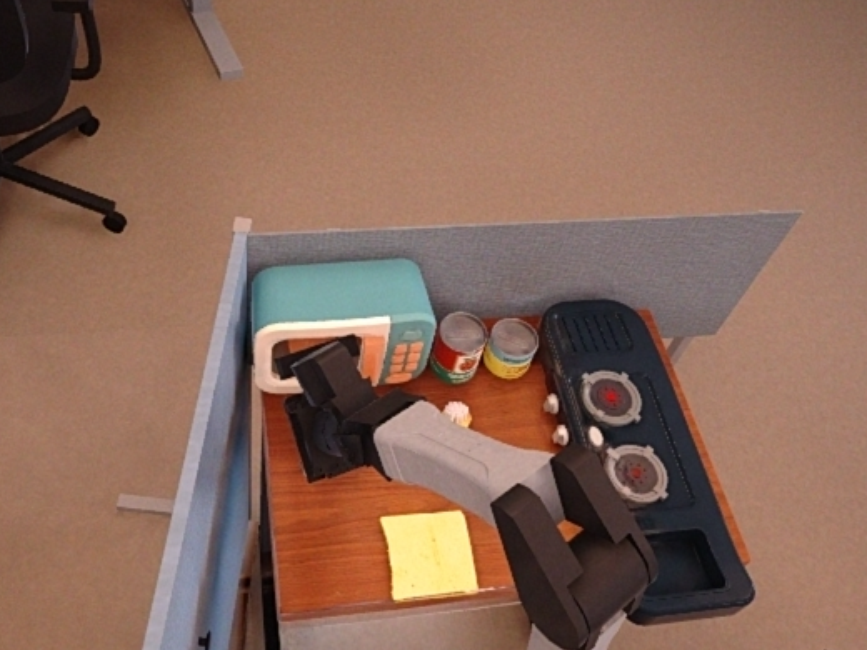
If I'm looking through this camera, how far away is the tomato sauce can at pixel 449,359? Around 120.9 centimetres
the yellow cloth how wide Around 10.2 centimetres
